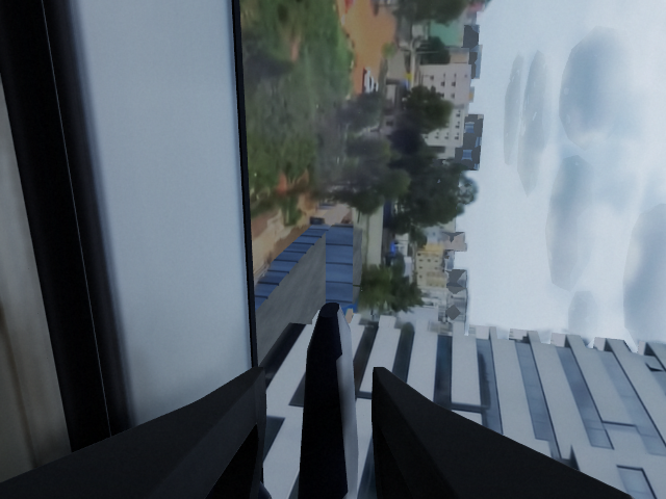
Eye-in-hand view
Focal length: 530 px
depth order pixel 523,475 vs pixel 195,5 - farther ... pixel 195,5
pixel 179,107 distance to camera ... 11.5 cm
distance from camera to pixel 165,175 ... 11.2 cm
depth of pixel 28,8 ... 7.7 cm
